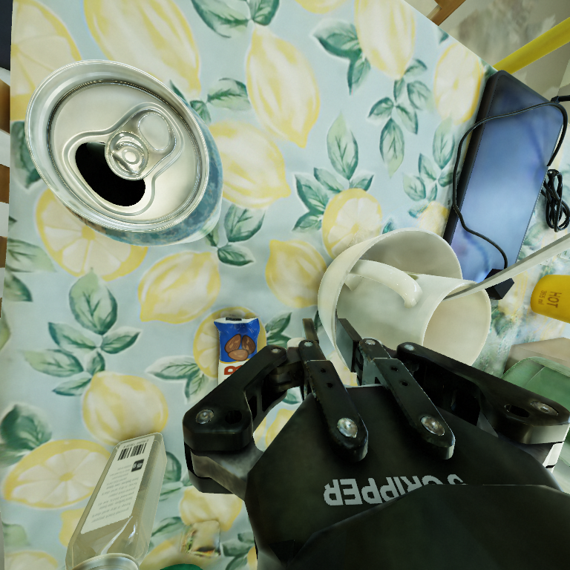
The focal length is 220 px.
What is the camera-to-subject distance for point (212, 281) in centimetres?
21.1

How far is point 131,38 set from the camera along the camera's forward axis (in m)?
0.160

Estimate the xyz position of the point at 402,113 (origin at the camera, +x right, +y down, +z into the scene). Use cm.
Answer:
(12.5, -18.2, 23.2)

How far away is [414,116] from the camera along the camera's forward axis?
23.7cm

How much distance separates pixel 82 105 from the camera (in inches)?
2.88

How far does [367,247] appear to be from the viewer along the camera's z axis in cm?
17.5

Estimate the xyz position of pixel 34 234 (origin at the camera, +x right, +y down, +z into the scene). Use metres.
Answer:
(-0.190, -0.039, 0.166)

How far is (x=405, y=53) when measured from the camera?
0.220 m

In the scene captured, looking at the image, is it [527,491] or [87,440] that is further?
[87,440]

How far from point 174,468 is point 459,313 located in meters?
0.330

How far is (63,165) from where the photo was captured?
75mm

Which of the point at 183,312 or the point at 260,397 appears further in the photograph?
the point at 183,312

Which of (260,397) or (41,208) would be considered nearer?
(260,397)

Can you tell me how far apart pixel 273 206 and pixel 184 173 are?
0.135 metres

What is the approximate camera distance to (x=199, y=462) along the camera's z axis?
7.1 centimetres

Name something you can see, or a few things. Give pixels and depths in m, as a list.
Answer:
- spice jar [116, 491]: 0.171 m
- drink can [168, 175]: 0.084 m
- black charging cable [555, 99]: 0.280 m
- silver spoon [505, 274]: 0.145 m

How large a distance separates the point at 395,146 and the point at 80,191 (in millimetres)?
276

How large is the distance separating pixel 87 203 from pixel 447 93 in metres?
0.350
